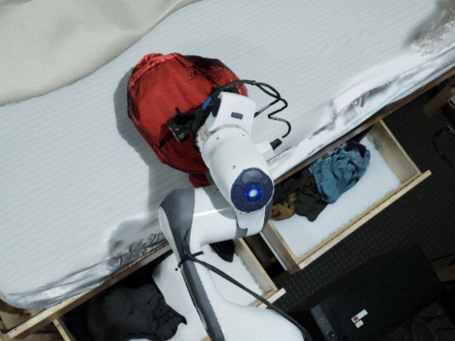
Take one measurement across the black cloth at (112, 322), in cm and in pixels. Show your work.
Real size ≈ 29.3 cm
Edge pixels: (72, 336), (168, 305)
Size in the image = √((168 − 72)² + (336 − 305)²) = 101 px
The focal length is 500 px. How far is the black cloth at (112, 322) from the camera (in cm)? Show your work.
Depth = focal length × real size ÷ size in the image = 500 × 29.3 ÷ 101 = 145.0 cm
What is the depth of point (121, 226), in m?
1.097
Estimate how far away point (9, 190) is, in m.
1.041
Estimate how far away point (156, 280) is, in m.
1.667
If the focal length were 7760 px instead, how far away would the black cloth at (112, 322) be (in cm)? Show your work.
Depth = focal length × real size ÷ size in the image = 7760 × 29.3 ÷ 101 = 2251.2 cm
